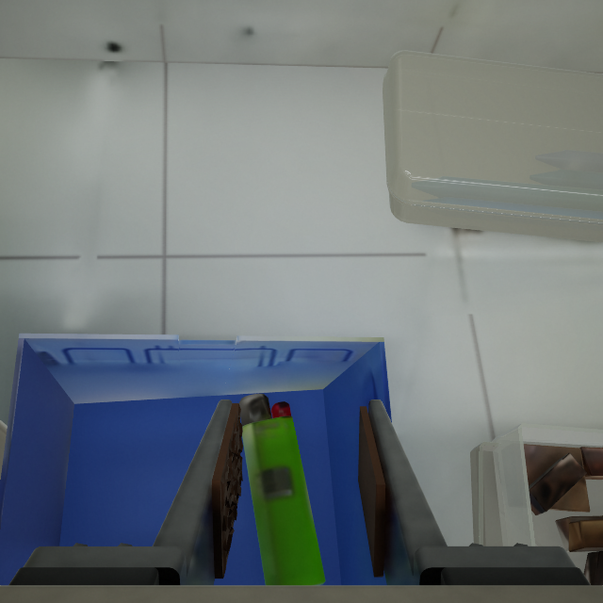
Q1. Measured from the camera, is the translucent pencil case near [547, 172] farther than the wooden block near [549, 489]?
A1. Yes

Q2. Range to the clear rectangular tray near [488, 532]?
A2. 30.5 cm

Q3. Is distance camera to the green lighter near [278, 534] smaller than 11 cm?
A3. No

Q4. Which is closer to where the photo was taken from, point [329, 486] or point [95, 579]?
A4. Point [95, 579]

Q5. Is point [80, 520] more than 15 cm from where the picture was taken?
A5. Yes

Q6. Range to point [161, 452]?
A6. 30.0 cm

